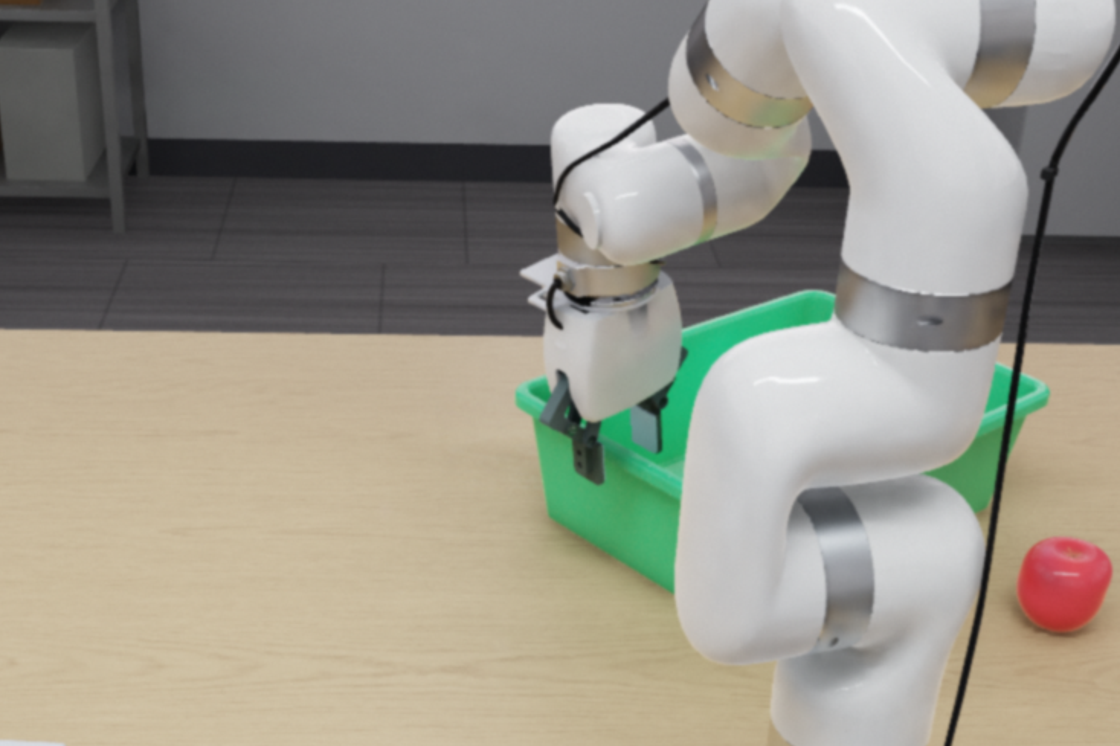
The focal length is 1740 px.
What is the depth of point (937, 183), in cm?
85.5
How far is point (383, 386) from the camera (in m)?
1.83
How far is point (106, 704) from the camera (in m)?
1.33
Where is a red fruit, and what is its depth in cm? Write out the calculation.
Location: (1064, 574)
Edge pixels: (1047, 630), (1077, 538)
Apparent span = √((1077 - 1047)² + (630 - 538)²) = 97 px
Real span ≈ 8.0 cm
Distance from the camera = focal length × real span / apparent span = 1740 × 8.0 / 97 = 143.5 cm
